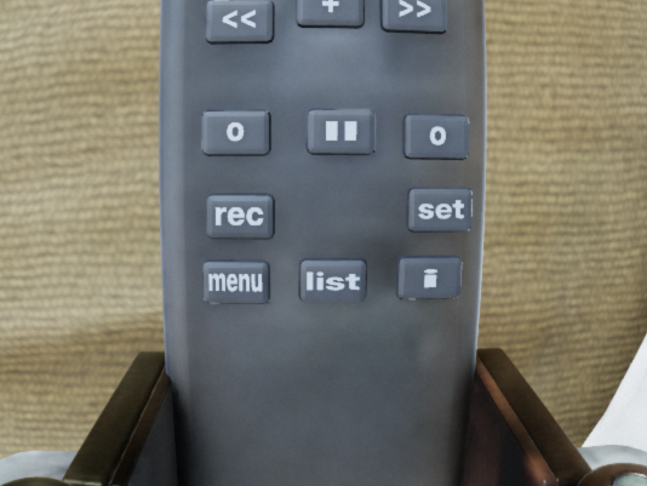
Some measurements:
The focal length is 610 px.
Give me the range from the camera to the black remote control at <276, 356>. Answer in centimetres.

8 cm

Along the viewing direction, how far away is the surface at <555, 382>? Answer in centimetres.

23 cm

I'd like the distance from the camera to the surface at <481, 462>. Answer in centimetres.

8 cm

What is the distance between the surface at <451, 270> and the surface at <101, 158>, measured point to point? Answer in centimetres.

15 cm

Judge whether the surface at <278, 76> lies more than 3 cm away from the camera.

yes

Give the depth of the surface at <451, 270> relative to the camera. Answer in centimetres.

8 cm

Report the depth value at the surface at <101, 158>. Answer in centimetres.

20 cm

